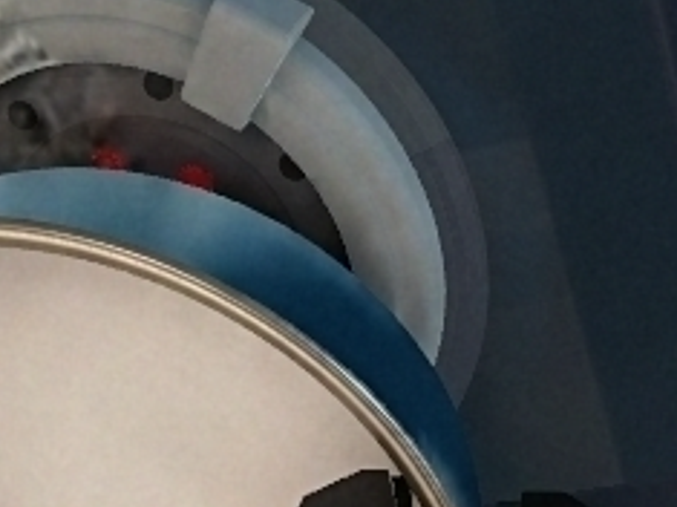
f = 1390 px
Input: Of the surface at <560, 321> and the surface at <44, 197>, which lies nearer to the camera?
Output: the surface at <44, 197>
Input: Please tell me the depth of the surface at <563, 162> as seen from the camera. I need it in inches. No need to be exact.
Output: about 7 inches
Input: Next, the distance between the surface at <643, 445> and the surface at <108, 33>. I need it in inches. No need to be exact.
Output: about 3 inches
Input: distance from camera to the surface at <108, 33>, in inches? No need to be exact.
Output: about 7 inches
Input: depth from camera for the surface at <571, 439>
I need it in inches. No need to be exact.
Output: about 7 inches
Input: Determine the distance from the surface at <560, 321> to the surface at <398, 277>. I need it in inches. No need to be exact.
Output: about 1 inch
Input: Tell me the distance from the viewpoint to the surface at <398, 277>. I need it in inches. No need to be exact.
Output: about 7 inches
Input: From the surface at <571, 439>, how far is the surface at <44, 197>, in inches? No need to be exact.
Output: about 3 inches
